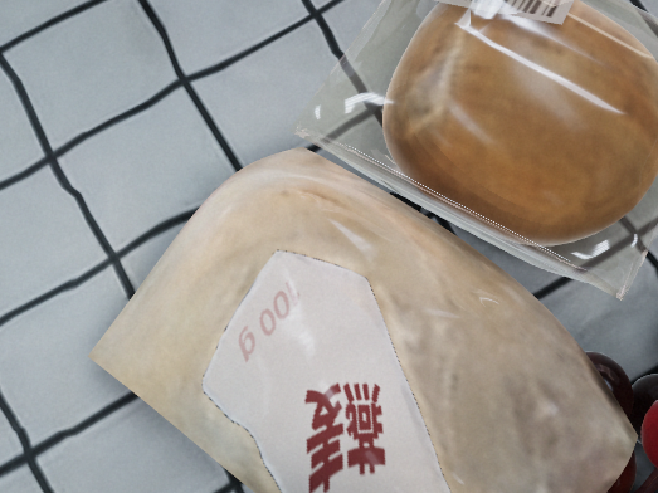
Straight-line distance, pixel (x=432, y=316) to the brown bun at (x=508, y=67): 7 centimetres.
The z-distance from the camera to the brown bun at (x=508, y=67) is 19 centimetres.
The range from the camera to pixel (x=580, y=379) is 20 centimetres.
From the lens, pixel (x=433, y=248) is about 20 centimetres away.
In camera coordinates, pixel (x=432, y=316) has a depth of 19 centimetres.
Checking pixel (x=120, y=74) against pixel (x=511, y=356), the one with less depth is pixel (x=511, y=356).
